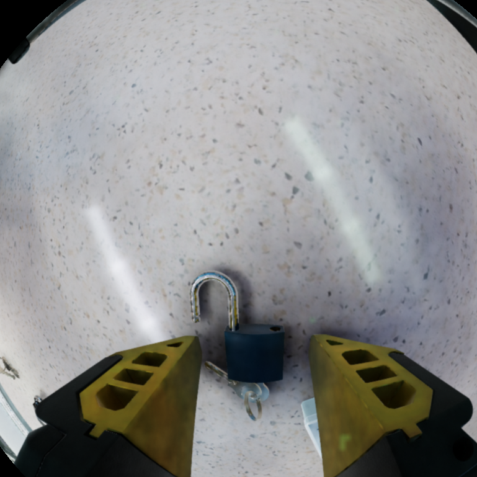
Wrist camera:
Only counting the approach direction, the point at x=338, y=117 is forward of the fingertip plane by 3.3 centimeters.
Projected onto the approach axis, the distance from the fingertips to the point at x=173, y=93 comes to 4.0 centimeters.
The tool-frame vertical offset from the gripper line to the point at x=338, y=117 comes out to 10.0 centimeters up.
The arm's lateral step to align the jaws with the point at x=413, y=133 is 8.4 centimeters to the right.
The tool-frame vertical offset from the gripper line to the point at x=173, y=93 comes out to 11.6 centimeters up.
